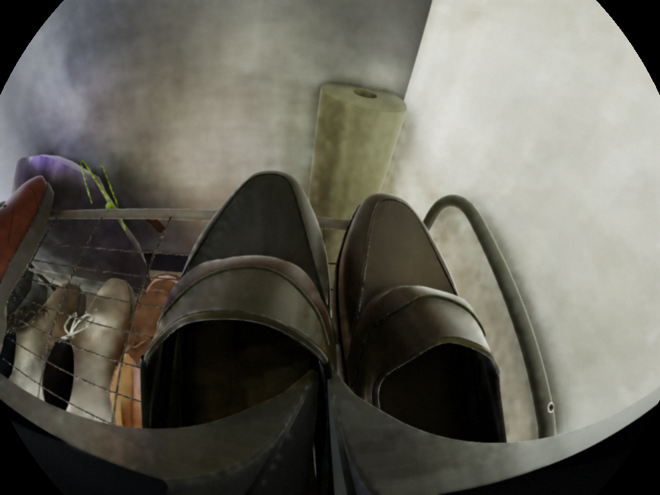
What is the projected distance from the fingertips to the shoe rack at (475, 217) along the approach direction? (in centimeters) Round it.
11
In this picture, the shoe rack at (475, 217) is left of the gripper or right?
right
